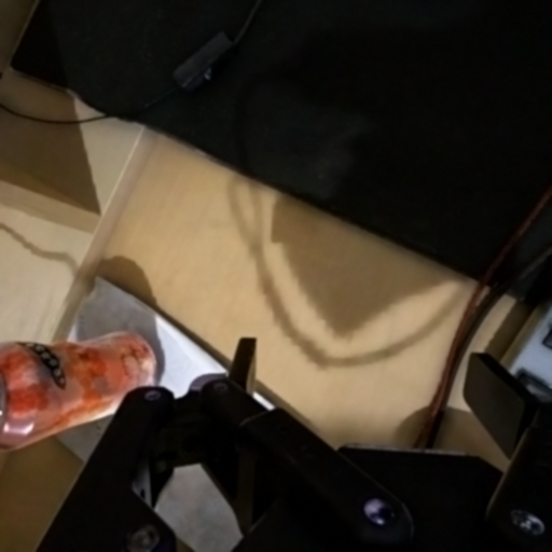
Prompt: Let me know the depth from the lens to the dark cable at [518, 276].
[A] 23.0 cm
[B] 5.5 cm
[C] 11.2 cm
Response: A

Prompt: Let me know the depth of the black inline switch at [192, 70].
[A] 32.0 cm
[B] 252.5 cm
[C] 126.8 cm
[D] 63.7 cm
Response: A

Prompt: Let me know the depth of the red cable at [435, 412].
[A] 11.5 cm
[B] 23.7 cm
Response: B

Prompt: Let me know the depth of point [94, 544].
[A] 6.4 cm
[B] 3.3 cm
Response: A

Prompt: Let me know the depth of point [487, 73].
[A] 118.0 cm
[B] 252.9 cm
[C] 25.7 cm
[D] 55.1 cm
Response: C

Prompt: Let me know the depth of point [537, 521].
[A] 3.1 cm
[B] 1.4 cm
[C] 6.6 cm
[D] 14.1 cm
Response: C

